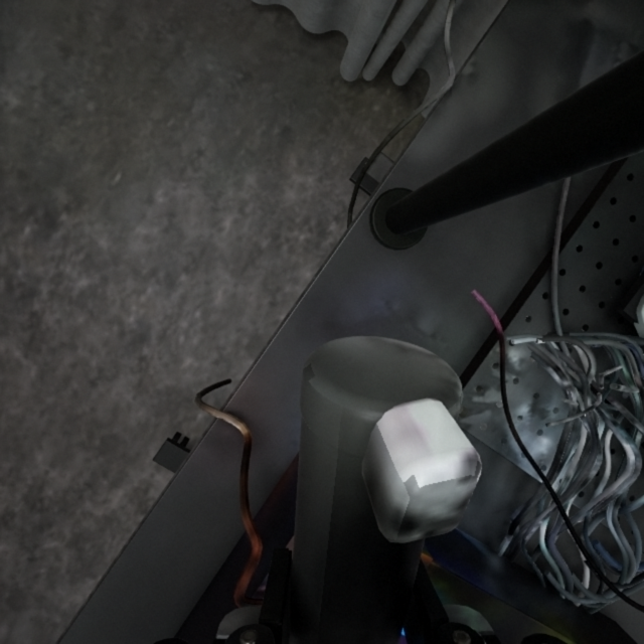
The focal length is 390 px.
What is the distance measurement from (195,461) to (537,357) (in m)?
0.316

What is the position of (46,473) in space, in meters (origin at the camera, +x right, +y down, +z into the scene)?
(-0.790, 0.435, 1.114)

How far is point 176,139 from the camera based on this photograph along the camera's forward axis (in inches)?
40.66

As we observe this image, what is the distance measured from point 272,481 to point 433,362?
0.290 meters

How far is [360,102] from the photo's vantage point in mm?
1079

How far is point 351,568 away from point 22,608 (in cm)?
160.6

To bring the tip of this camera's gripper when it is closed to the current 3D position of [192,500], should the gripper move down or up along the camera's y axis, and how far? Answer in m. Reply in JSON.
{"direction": "down", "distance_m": 0.064}

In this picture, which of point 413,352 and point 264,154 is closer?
point 413,352

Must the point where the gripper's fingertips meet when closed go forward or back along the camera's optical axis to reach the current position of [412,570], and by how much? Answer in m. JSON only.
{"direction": "back", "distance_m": 0.036}

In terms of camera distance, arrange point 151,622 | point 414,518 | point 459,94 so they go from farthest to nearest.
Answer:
point 151,622 → point 459,94 → point 414,518

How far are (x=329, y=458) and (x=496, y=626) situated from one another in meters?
0.304

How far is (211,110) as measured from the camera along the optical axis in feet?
3.391

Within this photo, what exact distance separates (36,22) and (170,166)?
1.458 feet

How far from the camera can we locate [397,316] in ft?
1.132

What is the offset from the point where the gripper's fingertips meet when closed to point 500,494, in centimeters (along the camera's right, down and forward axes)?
(16.6, 7.7, 23.8)

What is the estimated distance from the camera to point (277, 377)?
338 millimetres

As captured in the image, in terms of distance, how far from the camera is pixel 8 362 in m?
1.059

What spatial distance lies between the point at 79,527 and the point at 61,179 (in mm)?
991

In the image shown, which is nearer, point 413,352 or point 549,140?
point 413,352

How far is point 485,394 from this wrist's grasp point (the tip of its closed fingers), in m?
0.248

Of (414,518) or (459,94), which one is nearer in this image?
(414,518)

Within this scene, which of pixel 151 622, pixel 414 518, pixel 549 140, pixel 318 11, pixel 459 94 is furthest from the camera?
pixel 318 11

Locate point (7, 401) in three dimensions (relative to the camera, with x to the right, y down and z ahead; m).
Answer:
(-0.869, 0.221, 1.073)

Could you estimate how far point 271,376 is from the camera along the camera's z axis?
1.106 ft

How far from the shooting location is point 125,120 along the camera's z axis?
1.011 meters

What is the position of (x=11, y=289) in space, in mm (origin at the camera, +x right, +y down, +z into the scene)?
(-827, -87, 1034)

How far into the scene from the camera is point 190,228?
42.10 inches
